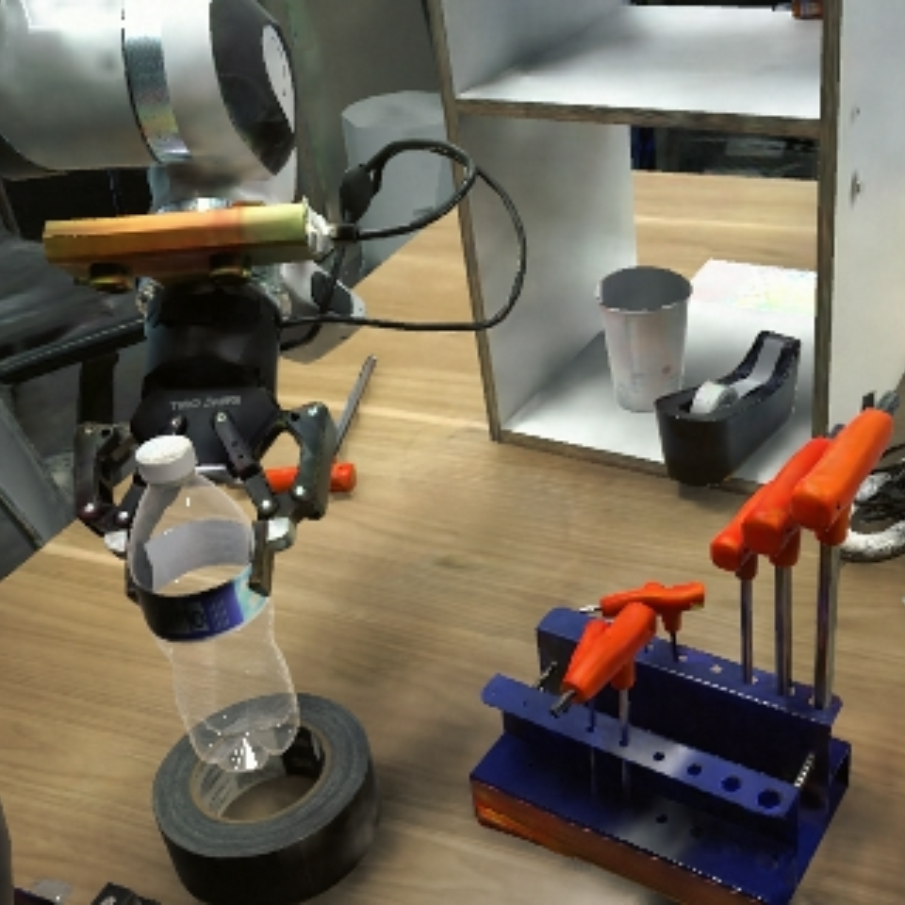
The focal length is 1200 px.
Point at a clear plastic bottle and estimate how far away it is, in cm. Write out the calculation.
Pixel: (188, 516)
Opposite edges: (152, 638), (274, 607)
Size in pixels = sqrt((274 - 152)**2 + (638 - 607)**2) = 126 px
Actual size ~ 6.3 cm
Depth = focal length * actual size / size in pixels = 1200 * 6.3 / 126 = 60.0 cm
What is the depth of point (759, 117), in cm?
80.8
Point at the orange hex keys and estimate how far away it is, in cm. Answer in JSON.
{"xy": [835, 468], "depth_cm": 57.5}
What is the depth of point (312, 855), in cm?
67.2
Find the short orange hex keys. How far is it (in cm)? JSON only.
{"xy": [617, 660], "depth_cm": 61.2}
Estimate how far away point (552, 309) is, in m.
1.122
